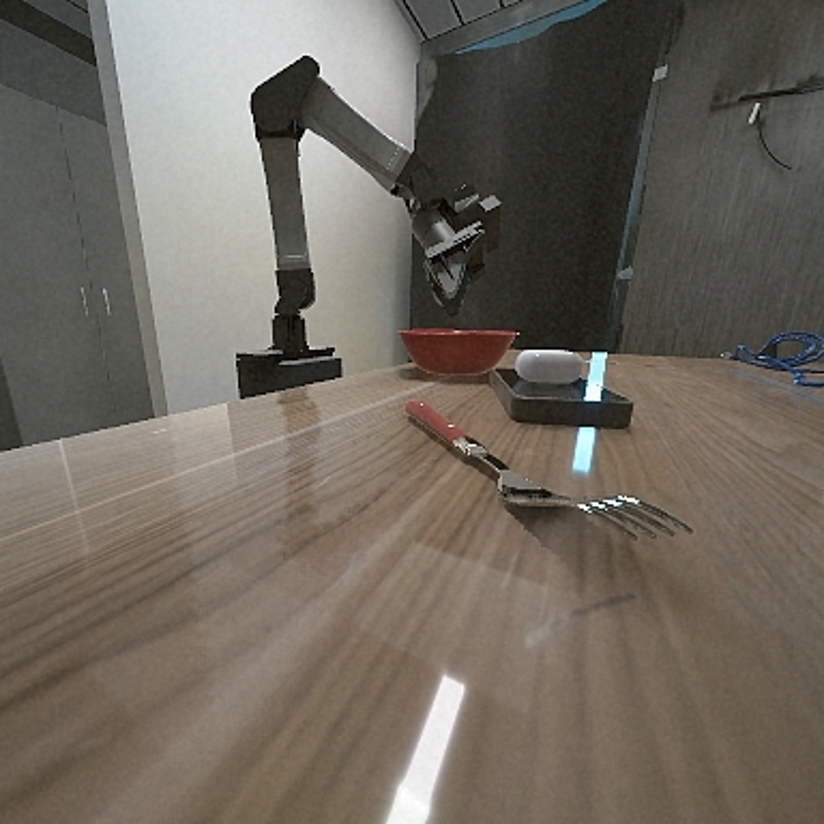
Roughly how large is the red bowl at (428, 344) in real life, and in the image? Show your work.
Physical size ≈ 12.3 cm
Edges: (407, 352), (505, 352)
Apparent size = 505 − 407 = 98 px
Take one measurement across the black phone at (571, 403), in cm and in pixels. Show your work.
Physical size ≈ 9.9 cm
Edges: (495, 393), (632, 412)
Apparent size = √((632 − 495)² + (412 − 393)²) = 138 px
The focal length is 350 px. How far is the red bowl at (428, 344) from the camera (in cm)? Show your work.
Distance = focal length × physical size ÷ apparent size = 350 × 12.3 ÷ 98 = 43.9 cm
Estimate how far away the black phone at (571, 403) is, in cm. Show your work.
Distance = focal length × physical size ÷ apparent size = 350 × 9.9 ÷ 138 = 25.1 cm
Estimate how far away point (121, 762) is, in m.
0.06
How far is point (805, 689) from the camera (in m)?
0.07
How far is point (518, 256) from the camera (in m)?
1.87
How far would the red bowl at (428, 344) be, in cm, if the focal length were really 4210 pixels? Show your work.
Distance = focal length × physical size ÷ apparent size = 4210 × 12.3 ÷ 98 = 528.4 cm
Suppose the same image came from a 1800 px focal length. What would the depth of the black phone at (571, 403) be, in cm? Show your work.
Distance = focal length × physical size ÷ apparent size = 1800 × 9.9 ÷ 138 = 129.1 cm
